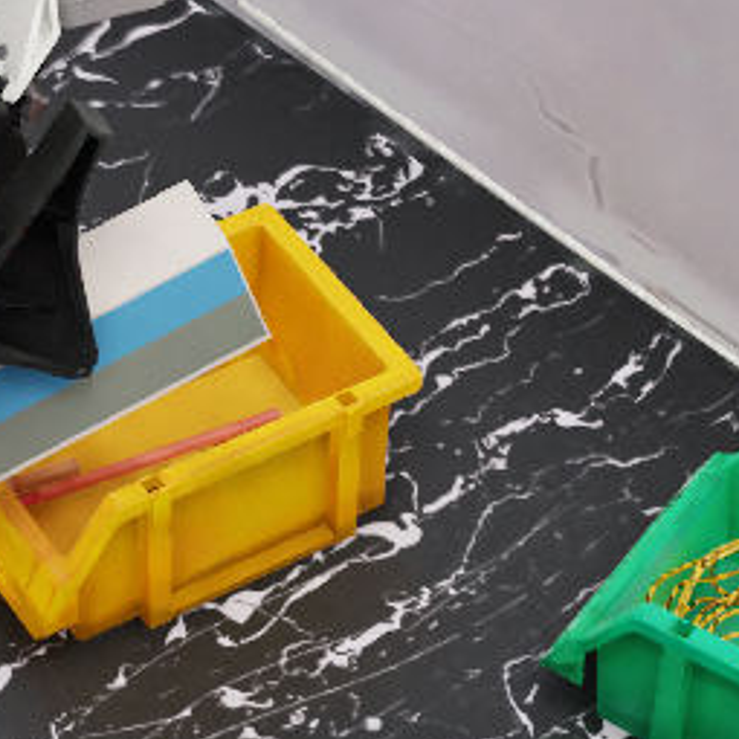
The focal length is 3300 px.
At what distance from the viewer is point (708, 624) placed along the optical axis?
1337 millimetres

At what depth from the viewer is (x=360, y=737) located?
1294mm

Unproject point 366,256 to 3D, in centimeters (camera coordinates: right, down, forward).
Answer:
(-0.1, -5.1, 148.5)

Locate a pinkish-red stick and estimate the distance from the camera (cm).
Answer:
(247, 427), 139.8 cm

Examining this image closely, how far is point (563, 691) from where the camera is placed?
1314mm

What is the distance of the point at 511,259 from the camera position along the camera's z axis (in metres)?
1.49

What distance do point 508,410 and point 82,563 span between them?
0.23 m

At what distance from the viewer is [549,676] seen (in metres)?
1.32

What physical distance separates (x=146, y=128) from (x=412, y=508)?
265 millimetres

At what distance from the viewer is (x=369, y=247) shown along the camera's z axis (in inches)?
58.63

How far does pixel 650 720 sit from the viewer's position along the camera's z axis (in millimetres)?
1286

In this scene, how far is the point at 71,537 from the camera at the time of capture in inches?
53.42

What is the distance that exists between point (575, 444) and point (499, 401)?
4.0 cm

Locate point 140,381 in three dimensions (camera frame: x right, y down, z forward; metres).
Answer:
(-0.084, 0.004, 1.208)

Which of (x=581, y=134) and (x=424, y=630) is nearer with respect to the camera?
(x=424, y=630)

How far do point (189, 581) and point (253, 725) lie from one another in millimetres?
74

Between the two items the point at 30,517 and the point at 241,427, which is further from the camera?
the point at 241,427
